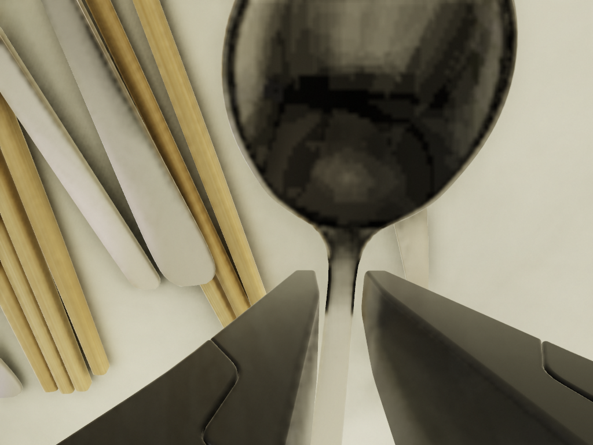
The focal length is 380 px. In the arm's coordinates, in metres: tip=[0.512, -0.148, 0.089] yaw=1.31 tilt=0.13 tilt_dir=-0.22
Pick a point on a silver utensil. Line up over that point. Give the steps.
Silver utensil: at (22, 92)
Spot straight below the gripper: (327, 180)
Offset right in the picture: about -0.076 m
Offset up in the picture: about 0.029 m
Picture right, in the arm's axes = (cos(yaw), sin(yaw)) = (cos(1.31), sin(1.31)) = (0.258, 0.966)
Picture up, in the arm's axes = (-sin(yaw), cos(yaw)) = (-0.966, 0.258)
Move = offset right * picture right + offset up * picture up = -0.076 * (0.258, 0.966) + 0.029 * (-0.966, 0.258) = (-0.048, -0.066) m
Target = tip + move = (0.512, -0.148) + (-0.048, -0.066) = (0.464, -0.214) m
Distance to move = sqrt((-0.048)^2 + (-0.066)^2) = 0.082 m
Lined up before the move (within 0.02 m)? 0.082 >= 0.02, so no
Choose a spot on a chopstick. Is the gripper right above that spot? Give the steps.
Chopstick: at (224, 214)
Spot straight below the gripper: (327, 180)
Offset right in the picture: about -0.032 m
Offset up in the picture: about -0.009 m
Picture right, in the arm's axes = (cos(yaw), sin(yaw)) = (cos(1.31), sin(1.31)) = (0.258, 0.966)
Picture up, in the arm's axes = (-sin(yaw), cos(yaw)) = (-0.966, 0.258)
Move = offset right * picture right + offset up * picture up = -0.032 * (0.258, 0.966) + (-0.009) * (-0.966, 0.258) = (0.000, -0.033) m
Target = tip + move = (0.512, -0.148) + (0.000, -0.033) = (0.512, -0.181) m
Distance to move = sqrt(0.000^2 + (-0.033)^2) = 0.033 m
Lined up (within 0.02 m)? 0.033 >= 0.02, so no
